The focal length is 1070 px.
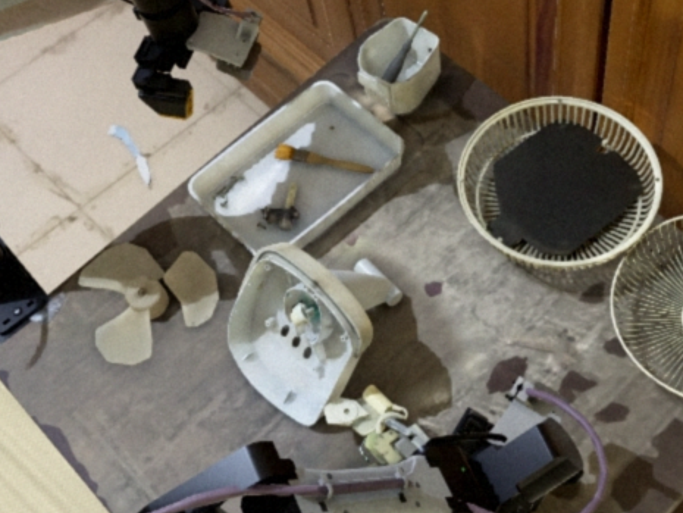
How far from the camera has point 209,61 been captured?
2.62 m

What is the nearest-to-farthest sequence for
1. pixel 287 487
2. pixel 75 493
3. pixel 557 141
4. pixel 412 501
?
pixel 287 487 → pixel 412 501 → pixel 557 141 → pixel 75 493

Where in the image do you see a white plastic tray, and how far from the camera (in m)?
(315, 196), 1.399 m

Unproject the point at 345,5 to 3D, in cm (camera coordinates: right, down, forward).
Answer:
(0.8, -43.9, 186.2)

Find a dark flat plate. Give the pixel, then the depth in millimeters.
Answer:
[576, 199], 1314 millimeters

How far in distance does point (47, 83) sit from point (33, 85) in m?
0.04

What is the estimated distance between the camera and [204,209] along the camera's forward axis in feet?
4.65

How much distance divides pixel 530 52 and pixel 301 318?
0.55m

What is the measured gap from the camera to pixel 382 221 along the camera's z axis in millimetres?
1369

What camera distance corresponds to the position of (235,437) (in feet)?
4.13

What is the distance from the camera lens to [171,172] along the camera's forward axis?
2479mm

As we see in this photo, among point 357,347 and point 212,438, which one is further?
point 212,438

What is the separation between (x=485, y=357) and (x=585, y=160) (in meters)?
0.29

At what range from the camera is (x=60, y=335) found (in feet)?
4.45

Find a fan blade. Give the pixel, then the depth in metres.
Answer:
(125, 269), 1.366 metres

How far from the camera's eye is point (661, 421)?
1191 millimetres

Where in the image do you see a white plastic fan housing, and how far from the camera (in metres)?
(270,365), 1.282 metres

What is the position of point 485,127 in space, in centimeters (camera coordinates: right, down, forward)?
(18.3, -16.4, 134.2)

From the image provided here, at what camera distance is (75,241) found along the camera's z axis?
95.47 inches

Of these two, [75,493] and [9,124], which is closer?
[75,493]

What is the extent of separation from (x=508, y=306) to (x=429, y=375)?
0.13m
